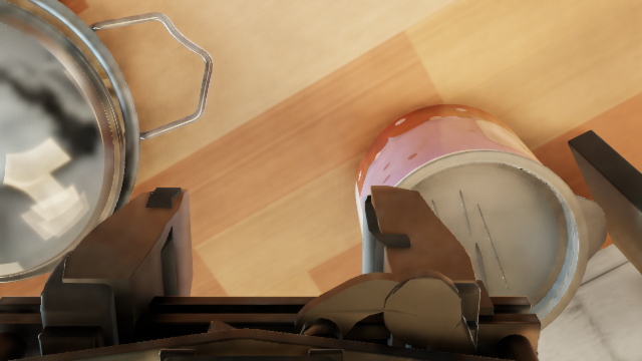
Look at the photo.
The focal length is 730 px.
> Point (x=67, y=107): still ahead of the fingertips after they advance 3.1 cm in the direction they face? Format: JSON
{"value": true}
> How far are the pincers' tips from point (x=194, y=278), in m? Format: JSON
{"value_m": 0.108}
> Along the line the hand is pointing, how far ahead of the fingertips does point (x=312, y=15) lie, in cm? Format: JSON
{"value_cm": 8.4}
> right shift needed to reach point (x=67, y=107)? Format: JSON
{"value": false}
